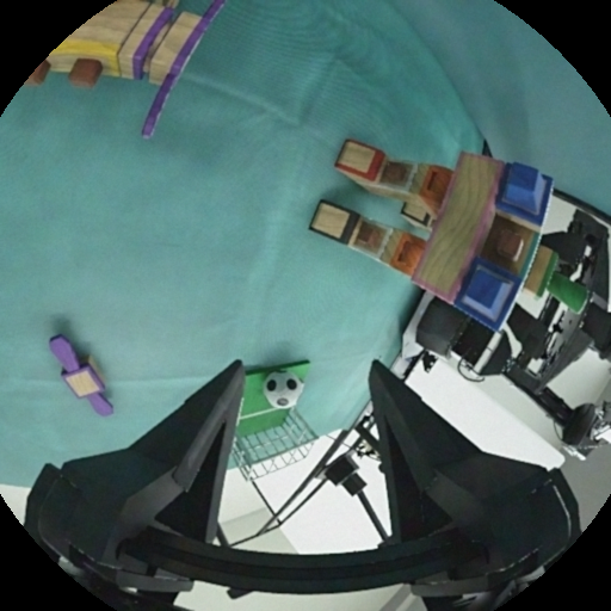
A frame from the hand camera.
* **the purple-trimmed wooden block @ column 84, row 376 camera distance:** 0.14 meters.
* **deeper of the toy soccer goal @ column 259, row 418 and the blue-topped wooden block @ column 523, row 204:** The toy soccer goal.
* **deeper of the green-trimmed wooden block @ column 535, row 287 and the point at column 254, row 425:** The point at column 254, row 425.
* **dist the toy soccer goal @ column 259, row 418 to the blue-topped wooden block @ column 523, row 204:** 0.36 meters.
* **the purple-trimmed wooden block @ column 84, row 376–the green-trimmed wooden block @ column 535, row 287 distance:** 0.33 meters.
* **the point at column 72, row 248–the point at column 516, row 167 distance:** 0.27 meters.
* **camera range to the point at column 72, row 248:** 0.11 meters.
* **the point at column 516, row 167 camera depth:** 0.08 meters.
